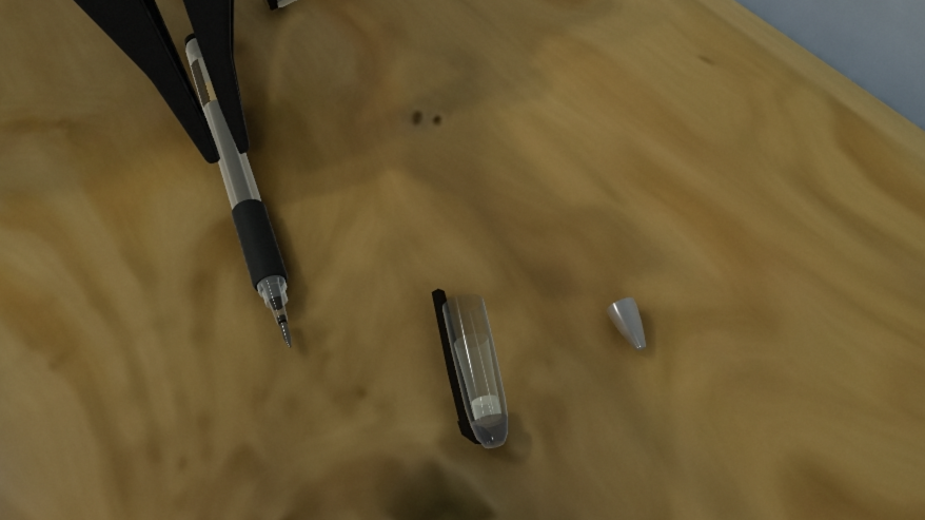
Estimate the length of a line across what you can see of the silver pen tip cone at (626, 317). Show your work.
True size ≈ 1.5 cm
Endpoints: (618, 300), (642, 349)
Apparent size = √((642 − 618)² + (349 − 300)²) = 55 px
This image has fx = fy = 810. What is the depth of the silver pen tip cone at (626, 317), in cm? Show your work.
Distance from the camera = focal length × true size ÷ apparent size = 810 × 1.5 ÷ 55 = 22.1 cm
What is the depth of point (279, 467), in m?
0.22
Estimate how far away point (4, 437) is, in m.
0.23
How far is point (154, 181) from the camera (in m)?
0.28
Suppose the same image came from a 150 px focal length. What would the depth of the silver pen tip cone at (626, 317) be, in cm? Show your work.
Distance from the camera = focal length × true size ÷ apparent size = 150 × 1.5 ÷ 55 = 4.1 cm
